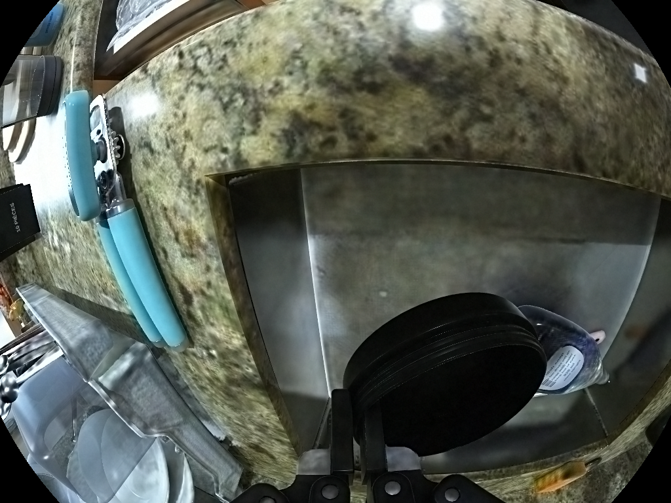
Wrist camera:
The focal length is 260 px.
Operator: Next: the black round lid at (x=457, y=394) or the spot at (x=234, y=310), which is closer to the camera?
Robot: The black round lid at (x=457, y=394)
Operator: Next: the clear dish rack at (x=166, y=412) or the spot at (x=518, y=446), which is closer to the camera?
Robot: The clear dish rack at (x=166, y=412)
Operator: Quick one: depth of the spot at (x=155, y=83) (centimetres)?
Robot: ~10.7 cm
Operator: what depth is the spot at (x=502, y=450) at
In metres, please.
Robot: ~0.250 m
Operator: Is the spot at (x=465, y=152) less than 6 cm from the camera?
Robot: Nope
